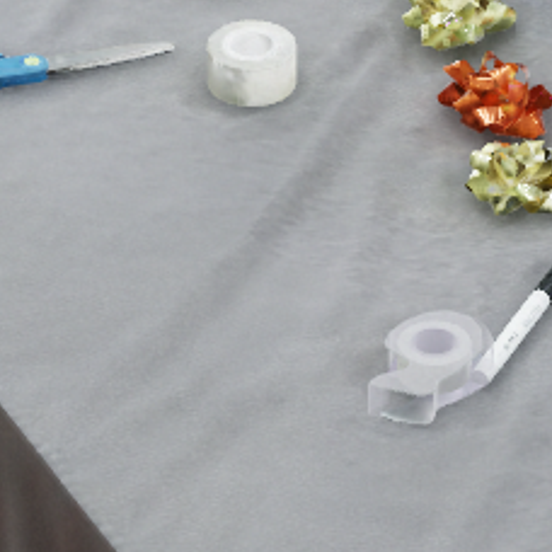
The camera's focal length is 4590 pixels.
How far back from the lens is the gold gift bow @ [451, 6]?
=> 2.80 m
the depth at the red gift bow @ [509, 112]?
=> 2.71 m
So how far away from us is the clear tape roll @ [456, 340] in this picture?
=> 2.53 m
